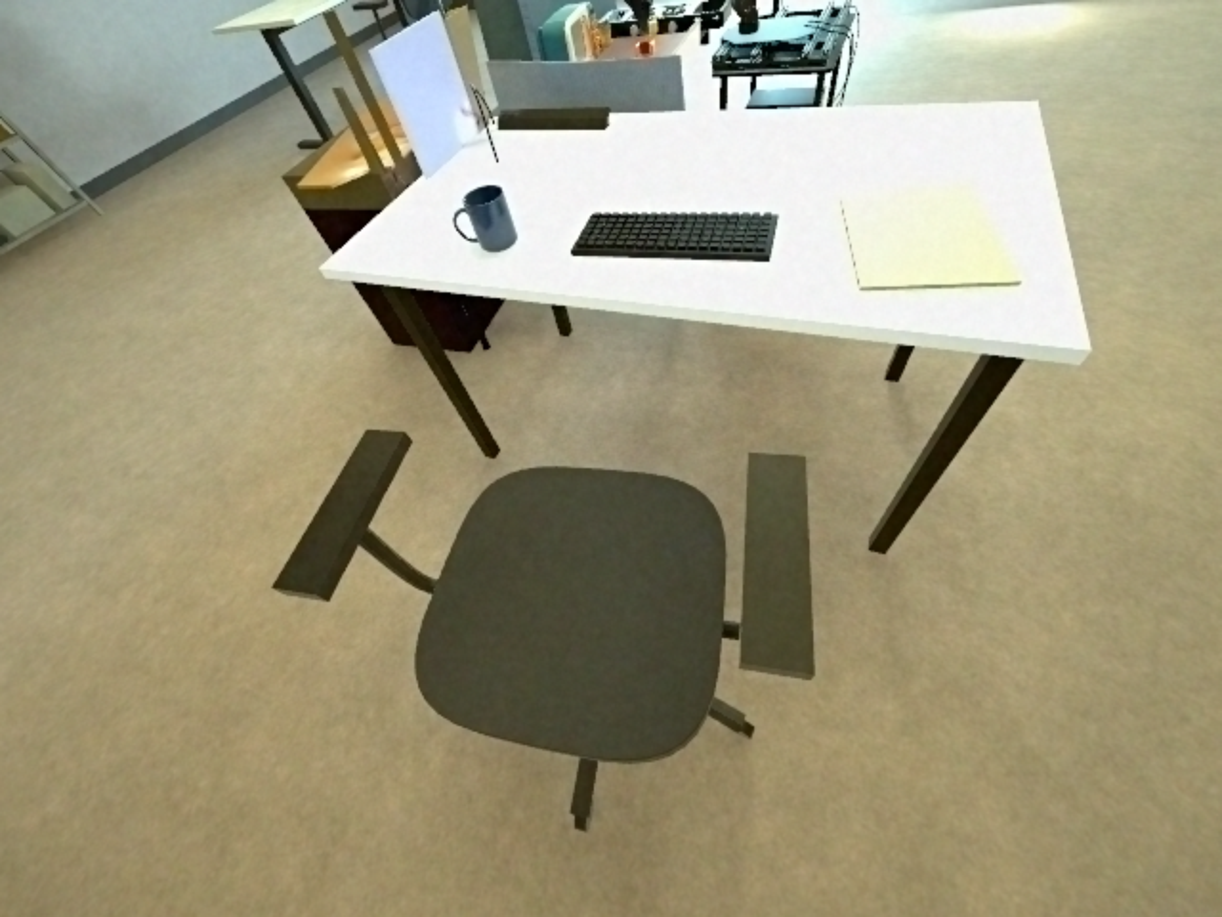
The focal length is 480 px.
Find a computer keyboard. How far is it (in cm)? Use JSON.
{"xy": [611, 239], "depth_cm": 89.1}
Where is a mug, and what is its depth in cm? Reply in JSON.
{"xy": [499, 230], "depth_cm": 92.5}
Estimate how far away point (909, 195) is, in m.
0.843
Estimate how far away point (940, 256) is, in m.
0.738
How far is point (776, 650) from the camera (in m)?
0.481
